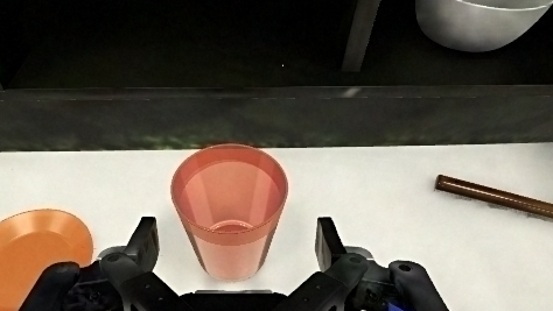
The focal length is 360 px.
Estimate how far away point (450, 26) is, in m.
0.320
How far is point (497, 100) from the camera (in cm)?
33.6
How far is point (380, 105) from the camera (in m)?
0.335
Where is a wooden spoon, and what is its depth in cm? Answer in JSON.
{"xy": [470, 189], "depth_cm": 32.4}
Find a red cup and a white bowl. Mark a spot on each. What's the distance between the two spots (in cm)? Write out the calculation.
Red cup: at (230, 216), depth ~ 30.5 cm
White bowl: at (462, 8), depth ~ 30.4 cm
Difference in the image plane ~ 26.4 cm
Depth difference = 30.5 - 30.4 = 0.1 cm
Total distance = sqrt(difference in the image plane**2 + depth difference**2) = sqrt(26.4**2 + 0.1**2) = 26.4 cm
